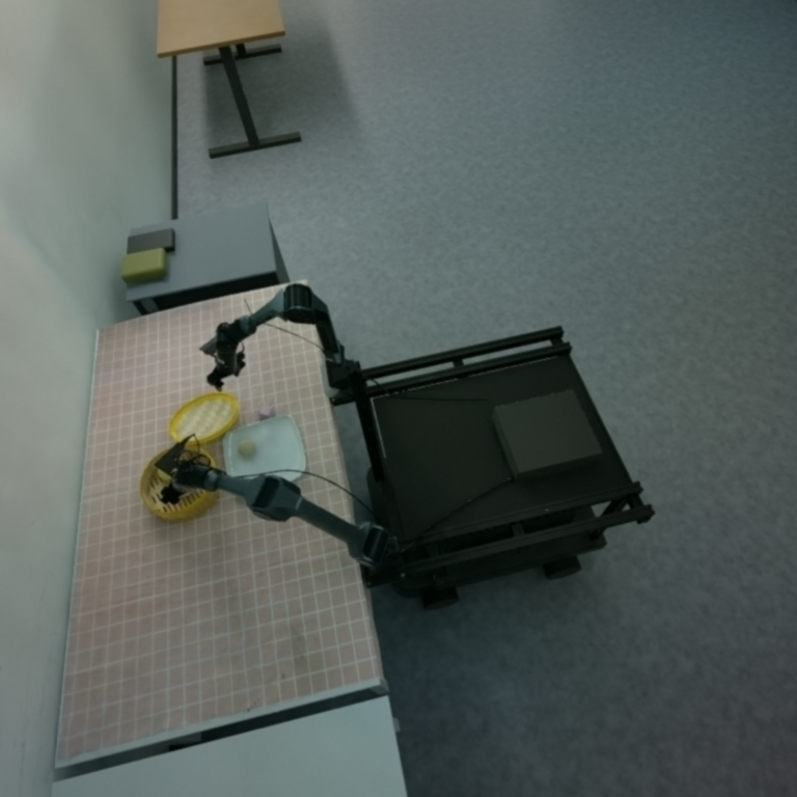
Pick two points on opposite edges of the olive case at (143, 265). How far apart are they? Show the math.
Actual size ≈ 17.3 cm
Edge pixels: (121, 270), (167, 261)
Size in the image = √((167 - 121)² + (270 - 261)²) = 47 px
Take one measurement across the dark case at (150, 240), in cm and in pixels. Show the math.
Actual size ≈ 19.7 cm
Edge pixels: (127, 241), (175, 240)
Size in the image = √((175 - 127)² + (241 - 240)²) = 48 px
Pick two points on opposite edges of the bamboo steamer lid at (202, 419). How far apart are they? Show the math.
Actual size ≈ 22.0 cm
Edge pixels: (171, 435), (236, 402)
Size in the image = √((236 - 171)² + (435 - 402)²) = 73 px
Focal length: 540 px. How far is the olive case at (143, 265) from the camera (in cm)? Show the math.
Distance from the camera = focal length · actual size / size in the image = 540 · 17.3 / 47 = 198.8 cm
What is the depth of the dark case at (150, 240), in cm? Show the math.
Distance from the camera = focal length · actual size / size in the image = 540 · 19.7 / 48 = 221.6 cm
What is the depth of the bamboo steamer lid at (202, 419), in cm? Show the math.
Distance from the camera = focal length · actual size / size in the image = 540 · 22.0 / 73 = 162.7 cm
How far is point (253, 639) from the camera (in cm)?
139.8
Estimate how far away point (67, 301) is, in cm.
185.6
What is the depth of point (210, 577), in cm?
149.0
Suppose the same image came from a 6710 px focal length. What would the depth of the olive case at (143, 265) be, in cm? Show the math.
Distance from the camera = focal length · actual size / size in the image = 6710 · 17.3 / 47 = 2469.9 cm
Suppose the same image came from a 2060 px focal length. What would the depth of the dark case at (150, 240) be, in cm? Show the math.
Distance from the camera = focal length · actual size / size in the image = 2060 · 19.7 / 48 = 845.5 cm
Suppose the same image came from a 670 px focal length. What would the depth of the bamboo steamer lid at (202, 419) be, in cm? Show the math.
Distance from the camera = focal length · actual size / size in the image = 670 · 22.0 / 73 = 201.9 cm
